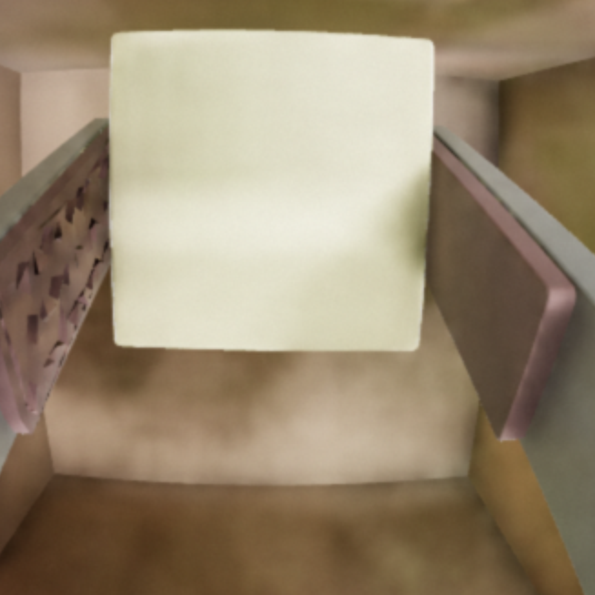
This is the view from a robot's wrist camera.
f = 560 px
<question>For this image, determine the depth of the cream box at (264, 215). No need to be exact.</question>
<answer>Maybe 0.08 m.</answer>
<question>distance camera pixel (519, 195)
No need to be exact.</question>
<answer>That's 0.07 m.</answer>
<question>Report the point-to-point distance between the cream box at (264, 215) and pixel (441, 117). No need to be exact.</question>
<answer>Close to 0.10 m.</answer>
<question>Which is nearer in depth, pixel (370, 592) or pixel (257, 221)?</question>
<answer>The nearer one is pixel (257, 221).</answer>
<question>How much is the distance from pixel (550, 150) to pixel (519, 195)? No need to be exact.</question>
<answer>The distance is about 0.08 m.</answer>
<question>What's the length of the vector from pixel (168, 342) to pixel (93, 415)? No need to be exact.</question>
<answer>It's about 0.11 m.</answer>
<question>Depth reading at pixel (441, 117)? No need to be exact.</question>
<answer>Roughly 0.16 m from the viewpoint.</answer>
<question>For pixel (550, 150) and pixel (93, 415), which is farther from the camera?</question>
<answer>Pixel (93, 415) is the farther one.</answer>
